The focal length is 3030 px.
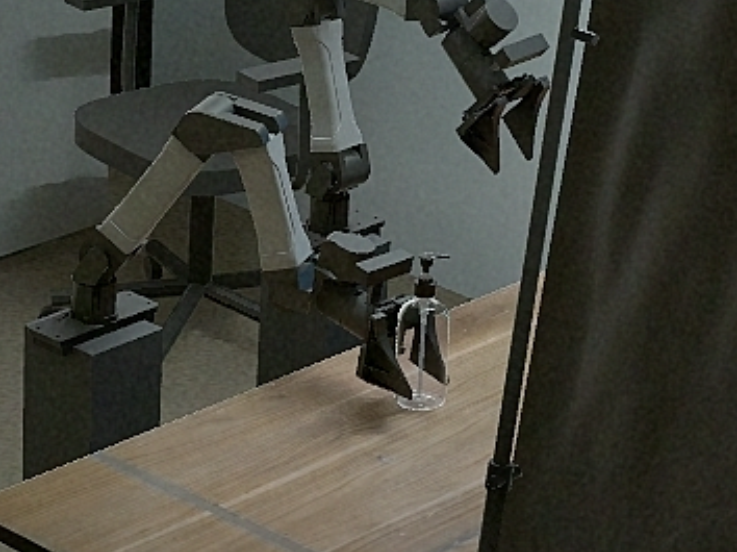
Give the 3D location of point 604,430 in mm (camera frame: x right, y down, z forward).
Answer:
(266, 173, 3403)

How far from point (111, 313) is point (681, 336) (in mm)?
1105

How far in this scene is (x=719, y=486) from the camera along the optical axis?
12.091ft

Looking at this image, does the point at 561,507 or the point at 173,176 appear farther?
the point at 173,176

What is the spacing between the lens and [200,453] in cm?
398.4

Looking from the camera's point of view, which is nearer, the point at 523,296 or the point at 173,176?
the point at 523,296

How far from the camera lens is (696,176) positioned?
3.391 meters

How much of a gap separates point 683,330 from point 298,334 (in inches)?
51.04

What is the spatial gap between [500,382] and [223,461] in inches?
18.70

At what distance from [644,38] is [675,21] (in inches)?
3.00

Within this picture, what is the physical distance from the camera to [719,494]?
369.3cm

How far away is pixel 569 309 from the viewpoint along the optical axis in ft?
10.592

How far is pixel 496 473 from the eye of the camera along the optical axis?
3241 mm

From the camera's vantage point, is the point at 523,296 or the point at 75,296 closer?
the point at 523,296

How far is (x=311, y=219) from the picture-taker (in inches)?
183.66

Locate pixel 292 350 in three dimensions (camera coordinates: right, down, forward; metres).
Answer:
(-0.118, 0.117, 4.710)

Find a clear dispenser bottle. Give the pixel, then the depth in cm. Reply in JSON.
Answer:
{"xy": [415, 317], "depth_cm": 404.4}

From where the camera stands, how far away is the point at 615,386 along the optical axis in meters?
3.396
